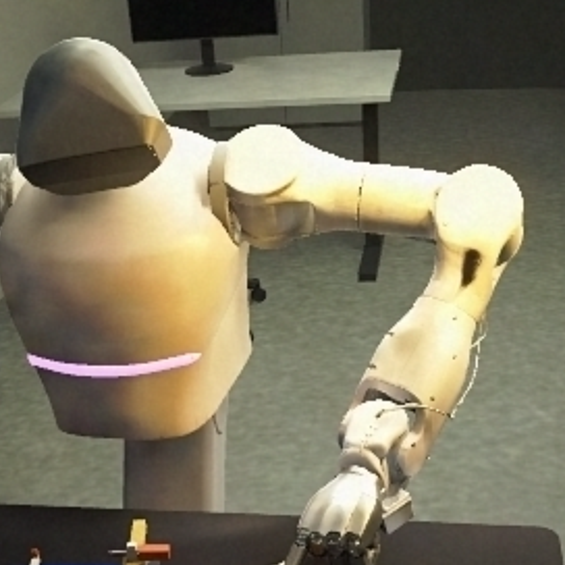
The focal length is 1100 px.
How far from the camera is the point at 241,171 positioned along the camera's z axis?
1.47 meters

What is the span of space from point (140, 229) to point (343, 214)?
0.877 ft

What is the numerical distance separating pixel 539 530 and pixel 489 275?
0.39m

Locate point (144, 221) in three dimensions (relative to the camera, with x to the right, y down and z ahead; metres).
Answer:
(-0.181, -0.079, 1.440)

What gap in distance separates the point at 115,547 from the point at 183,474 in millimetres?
207

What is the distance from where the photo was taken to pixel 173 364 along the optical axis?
4.817 ft

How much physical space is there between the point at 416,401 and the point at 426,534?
0.948 feet

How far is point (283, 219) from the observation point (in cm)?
150.3

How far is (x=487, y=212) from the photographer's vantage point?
1.39 metres

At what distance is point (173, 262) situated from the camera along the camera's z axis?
1430 mm

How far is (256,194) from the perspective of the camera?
56.99 inches

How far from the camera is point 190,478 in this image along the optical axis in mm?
1712

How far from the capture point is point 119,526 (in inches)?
62.56

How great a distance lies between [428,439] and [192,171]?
0.49 m

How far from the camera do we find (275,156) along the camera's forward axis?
147.5cm

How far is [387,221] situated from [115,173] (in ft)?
1.17

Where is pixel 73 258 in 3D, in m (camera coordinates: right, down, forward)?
(-0.273, -0.031, 1.431)

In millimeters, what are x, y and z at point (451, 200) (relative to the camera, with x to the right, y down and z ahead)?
(210, -101, 1407)
